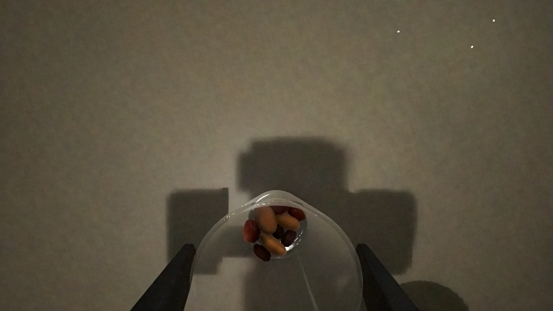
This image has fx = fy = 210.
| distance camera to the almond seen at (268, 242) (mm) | 148 |
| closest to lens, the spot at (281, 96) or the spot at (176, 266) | spot at (176, 266) |
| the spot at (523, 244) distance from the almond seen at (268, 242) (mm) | 213 |
